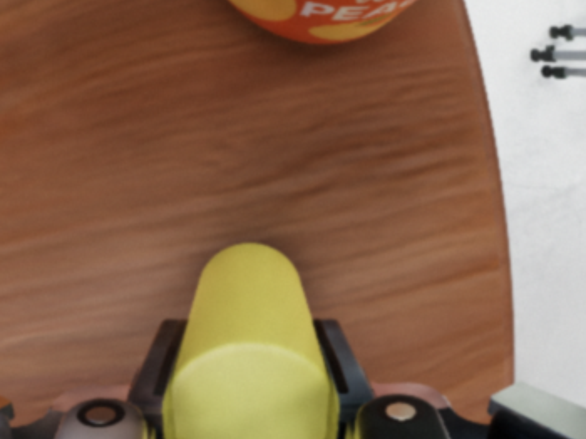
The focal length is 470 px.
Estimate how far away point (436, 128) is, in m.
0.13
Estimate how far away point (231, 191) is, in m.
0.13
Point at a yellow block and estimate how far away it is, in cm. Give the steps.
Pixel: (226, 386)
Endpoints: (177, 358), (323, 358)
Span in pixels = 323 - 177 = 146 px
Real span: about 2.5 cm
Depth = focal length * real span / span in pixels = 470 * 2.5 / 146 = 8.0 cm
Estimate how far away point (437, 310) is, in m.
0.14
